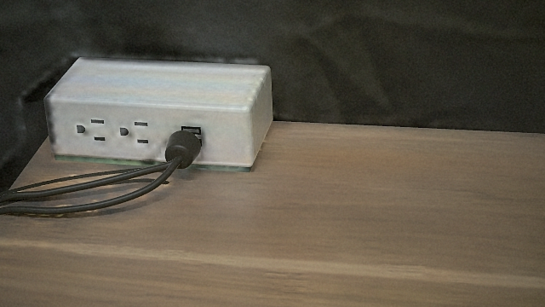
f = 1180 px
<question>Estimate how far pixel (261, 165) lies from the white power outlet box seen at (226, 124) in the physical scene. Round it. Spell it out.</question>
<answer>Four centimetres.</answer>
<question>Given pixel (374, 85) and pixel (358, 249), return the one farther from the camera.</question>
<answer>Pixel (374, 85).</answer>
<question>Distance from pixel (374, 85) to pixel (358, 249)? Round it. Spell it out.</question>
<answer>Sixteen centimetres.</answer>
<question>Say how far pixel (108, 13) is from pixel (89, 161). Round it. Spell it out.</question>
<answer>Eleven centimetres.</answer>
<question>Tell me the distance from the viewpoint to pixel (89, 161). Round it. Spell it out.</question>
<answer>Seventy-nine centimetres.</answer>
<question>Give me the depth of the white power outlet box seen at (226, 124). Round it. Spell it out.</question>
<answer>Seventy-six centimetres.</answer>
<question>Estimate the true distance between pixel (39, 27) and pixel (82, 21). Round it. Spell it out.</question>
<answer>Three centimetres.</answer>
